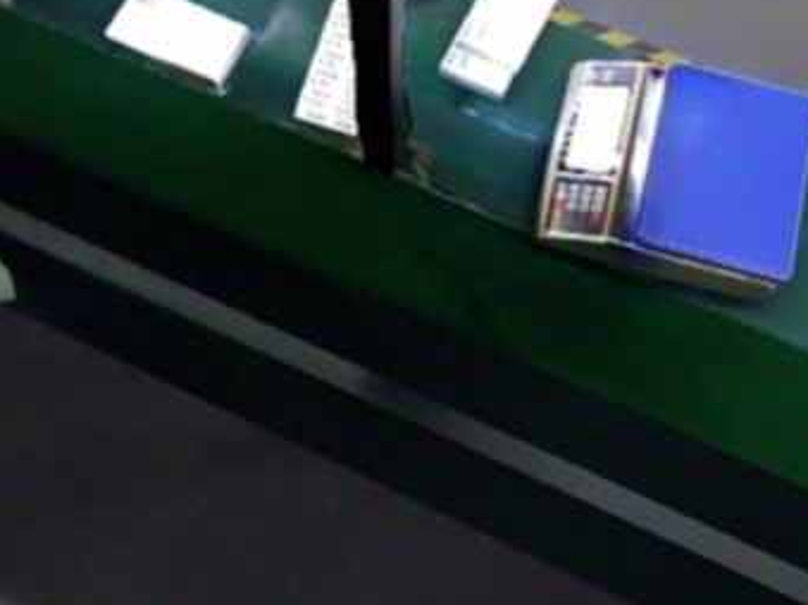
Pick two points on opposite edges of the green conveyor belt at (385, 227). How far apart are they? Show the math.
True span ≈ 17.4 cm
Edges: (359, 287), (406, 183)
Span in pixels = √((406 - 359)² + (287 - 183)²) = 114 px
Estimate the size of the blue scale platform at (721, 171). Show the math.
True span ≈ 21.8 cm
Edges: (651, 157), (805, 189)
Span in pixels = √((805 - 651)² + (189 - 157)²) = 157 px
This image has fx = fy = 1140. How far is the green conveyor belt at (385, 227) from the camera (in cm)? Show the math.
Distance from the camera = focal length × true span / span in pixels = 1140 × 17.4 / 114 = 174.0 cm
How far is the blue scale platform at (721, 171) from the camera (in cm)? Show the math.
Distance from the camera = focal length × true span / span in pixels = 1140 × 21.8 / 157 = 158.3 cm
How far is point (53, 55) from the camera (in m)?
1.787
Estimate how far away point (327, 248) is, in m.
1.669
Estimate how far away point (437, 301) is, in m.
1.639
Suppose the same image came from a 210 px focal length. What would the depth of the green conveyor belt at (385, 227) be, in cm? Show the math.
Distance from the camera = focal length × true span / span in pixels = 210 × 17.4 / 114 = 32.1 cm
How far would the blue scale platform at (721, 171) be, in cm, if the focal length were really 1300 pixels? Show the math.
Distance from the camera = focal length × true span / span in pixels = 1300 × 21.8 / 157 = 180.5 cm
